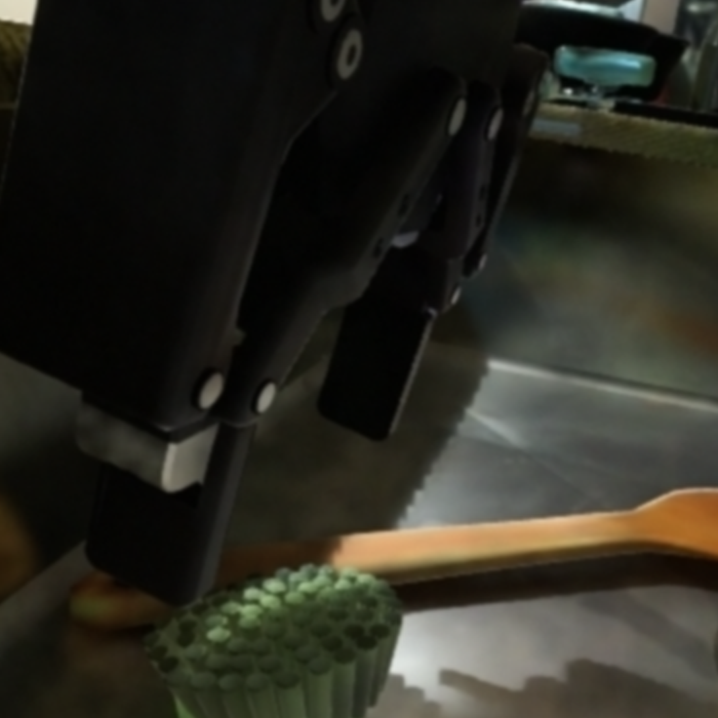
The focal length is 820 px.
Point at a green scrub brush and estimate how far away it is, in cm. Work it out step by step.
Location: (238, 669)
Edge pixels: (178, 717), (401, 609)
Size in the image = sqrt((401 - 178)^2 + (717 - 609)^2) = 248 px
Real size ≈ 5.9 cm
Depth = focal length * real size / size in the image = 820 * 5.9 / 248 = 19.5 cm
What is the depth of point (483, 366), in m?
0.519
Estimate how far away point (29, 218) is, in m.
0.093
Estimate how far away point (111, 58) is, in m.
0.086
